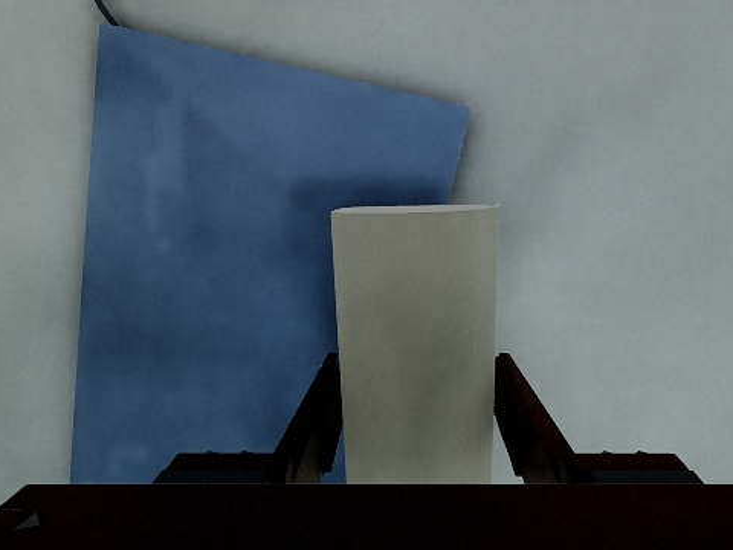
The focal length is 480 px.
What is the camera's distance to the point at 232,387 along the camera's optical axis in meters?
0.222

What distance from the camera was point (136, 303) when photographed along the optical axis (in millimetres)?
217

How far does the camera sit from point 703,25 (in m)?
0.174

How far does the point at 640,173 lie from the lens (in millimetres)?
189

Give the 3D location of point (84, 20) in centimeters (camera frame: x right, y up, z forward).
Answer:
(-11.2, 10.2, 20.3)

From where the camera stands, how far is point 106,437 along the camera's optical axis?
0.773ft

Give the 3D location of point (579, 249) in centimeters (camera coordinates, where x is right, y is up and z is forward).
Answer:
(9.3, 1.1, 20.0)

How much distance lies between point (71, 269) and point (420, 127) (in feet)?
0.557

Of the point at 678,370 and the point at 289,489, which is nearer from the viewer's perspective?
the point at 289,489

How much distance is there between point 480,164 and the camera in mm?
197

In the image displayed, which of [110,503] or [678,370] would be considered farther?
[678,370]

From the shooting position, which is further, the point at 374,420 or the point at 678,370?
the point at 678,370

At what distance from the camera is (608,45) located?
0.591ft

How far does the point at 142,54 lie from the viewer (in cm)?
19.2

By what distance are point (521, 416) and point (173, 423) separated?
0.543 feet

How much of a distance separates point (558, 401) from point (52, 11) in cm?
27.1

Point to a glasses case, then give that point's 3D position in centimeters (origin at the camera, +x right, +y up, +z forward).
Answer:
[399, 411], at (1.1, -4.4, 15.5)

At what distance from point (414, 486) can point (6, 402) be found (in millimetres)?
244
